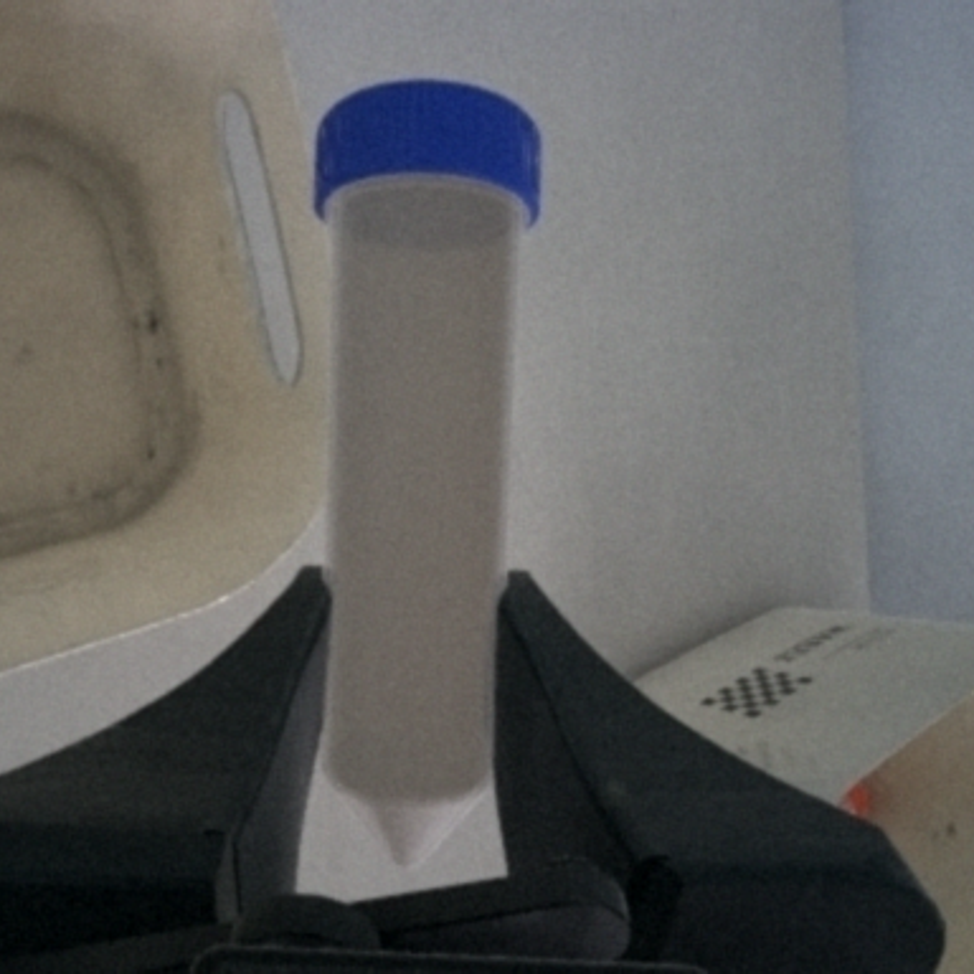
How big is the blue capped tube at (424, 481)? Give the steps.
Physical size ≈ 9.9 cm
Endpoints: (421, 861), (427, 172)
Size in pixels = √((427 - 421)² + (861 - 172)²) = 689 px
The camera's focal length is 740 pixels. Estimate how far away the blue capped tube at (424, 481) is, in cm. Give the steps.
Distance = focal length × physical size / size in pixels = 740 × 9.9 / 689 = 10.6 cm
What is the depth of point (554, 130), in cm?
38.5
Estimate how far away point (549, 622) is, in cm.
10.1
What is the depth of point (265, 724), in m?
0.075
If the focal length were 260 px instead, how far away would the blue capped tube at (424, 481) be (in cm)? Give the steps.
Distance = focal length × physical size / size in pixels = 260 × 9.9 / 689 = 3.7 cm
